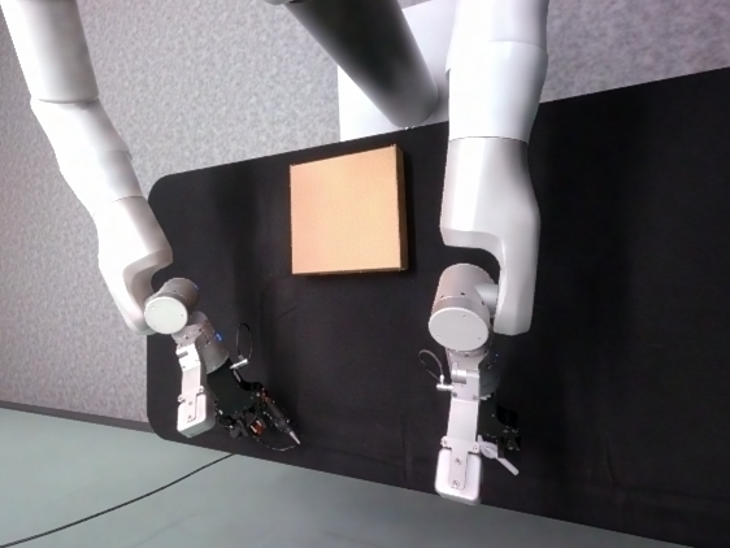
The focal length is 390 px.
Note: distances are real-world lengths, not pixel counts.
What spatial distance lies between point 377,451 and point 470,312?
1.308ft

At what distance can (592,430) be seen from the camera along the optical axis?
55.6cm

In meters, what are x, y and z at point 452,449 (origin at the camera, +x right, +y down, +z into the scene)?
(0.086, 0.175, 0.403)

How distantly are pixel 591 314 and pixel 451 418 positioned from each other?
0.912 ft

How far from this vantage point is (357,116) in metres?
1.228

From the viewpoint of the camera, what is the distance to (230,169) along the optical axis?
2.646 feet

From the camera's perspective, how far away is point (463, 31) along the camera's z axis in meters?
0.368

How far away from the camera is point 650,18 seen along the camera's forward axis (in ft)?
3.800

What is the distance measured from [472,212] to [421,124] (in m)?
0.873

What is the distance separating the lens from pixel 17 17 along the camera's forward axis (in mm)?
456

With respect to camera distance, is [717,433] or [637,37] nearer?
[717,433]

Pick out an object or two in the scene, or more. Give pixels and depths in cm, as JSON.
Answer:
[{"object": "brown cardboard box", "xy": [340, 233], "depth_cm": 65.9}]

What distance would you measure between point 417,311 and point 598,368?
0.852 feet

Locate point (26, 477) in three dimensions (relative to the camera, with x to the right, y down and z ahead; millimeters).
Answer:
(-1211, 724, 1373)

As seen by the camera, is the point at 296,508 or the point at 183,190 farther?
the point at 296,508

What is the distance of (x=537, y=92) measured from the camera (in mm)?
366

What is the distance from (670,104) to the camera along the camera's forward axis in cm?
52.9

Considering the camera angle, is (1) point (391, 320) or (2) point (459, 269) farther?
(1) point (391, 320)
